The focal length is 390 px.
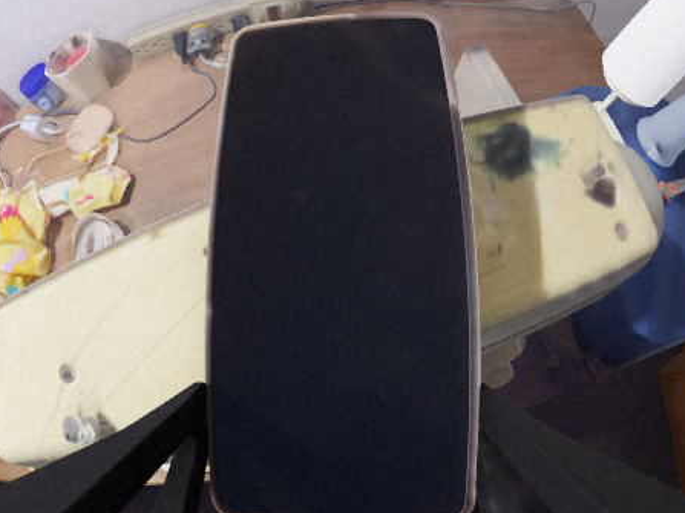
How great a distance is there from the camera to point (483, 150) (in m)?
0.15

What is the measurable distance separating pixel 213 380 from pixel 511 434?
0.08 meters

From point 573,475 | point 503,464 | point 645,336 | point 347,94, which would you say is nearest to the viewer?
point 573,475

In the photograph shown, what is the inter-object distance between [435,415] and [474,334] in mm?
24

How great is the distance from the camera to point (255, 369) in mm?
103

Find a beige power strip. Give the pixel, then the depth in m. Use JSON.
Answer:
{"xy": [291, 8], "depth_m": 0.482}

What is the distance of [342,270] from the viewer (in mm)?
107

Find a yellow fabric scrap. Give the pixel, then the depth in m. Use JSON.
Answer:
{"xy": [106, 184], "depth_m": 0.423}

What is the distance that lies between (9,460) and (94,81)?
1.689 ft

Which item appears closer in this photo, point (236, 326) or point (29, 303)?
point (236, 326)

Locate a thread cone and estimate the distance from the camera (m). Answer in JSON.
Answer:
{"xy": [673, 17], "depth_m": 0.129}

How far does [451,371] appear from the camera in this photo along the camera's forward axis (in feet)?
0.32

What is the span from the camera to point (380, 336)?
0.10 m

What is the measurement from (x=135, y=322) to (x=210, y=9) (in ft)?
1.70

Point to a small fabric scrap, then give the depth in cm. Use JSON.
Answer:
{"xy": [109, 144], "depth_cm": 45.6}

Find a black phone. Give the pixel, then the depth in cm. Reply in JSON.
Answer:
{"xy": [345, 264], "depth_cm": 10.7}

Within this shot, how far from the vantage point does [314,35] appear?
123 mm

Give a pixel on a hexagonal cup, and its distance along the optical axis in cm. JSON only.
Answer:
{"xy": [100, 77], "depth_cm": 44.7}

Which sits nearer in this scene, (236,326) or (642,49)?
(236,326)

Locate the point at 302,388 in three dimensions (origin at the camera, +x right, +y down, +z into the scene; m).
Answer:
(-0.011, 0.036, 0.101)

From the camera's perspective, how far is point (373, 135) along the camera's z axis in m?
0.11

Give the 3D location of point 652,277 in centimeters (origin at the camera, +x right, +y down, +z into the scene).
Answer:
(34.5, 2.0, 34.0)

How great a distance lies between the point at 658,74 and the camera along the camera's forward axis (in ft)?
0.53
